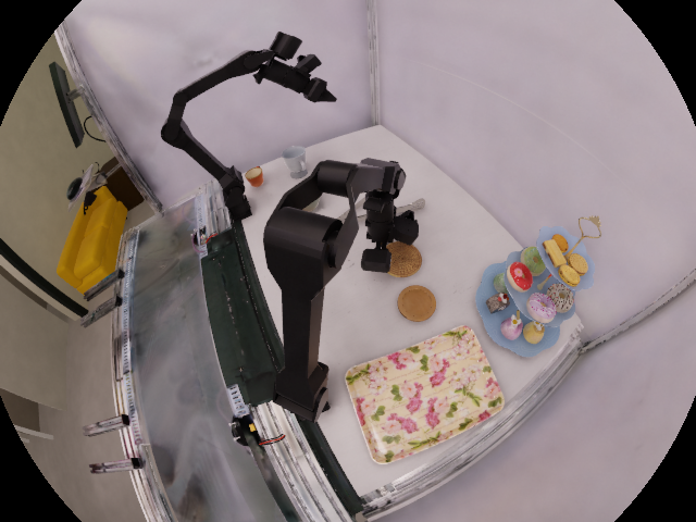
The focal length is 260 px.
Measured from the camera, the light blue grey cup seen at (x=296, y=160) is 79.6 centimeters away.
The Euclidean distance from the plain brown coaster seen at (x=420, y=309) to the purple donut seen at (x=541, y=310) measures 26.7 centimeters.
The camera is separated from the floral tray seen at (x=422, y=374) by 48.0 centimeters.
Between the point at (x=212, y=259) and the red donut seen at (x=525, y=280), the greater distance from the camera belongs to the point at (x=212, y=259).
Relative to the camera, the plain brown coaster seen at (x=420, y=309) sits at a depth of 55.9 centimeters.
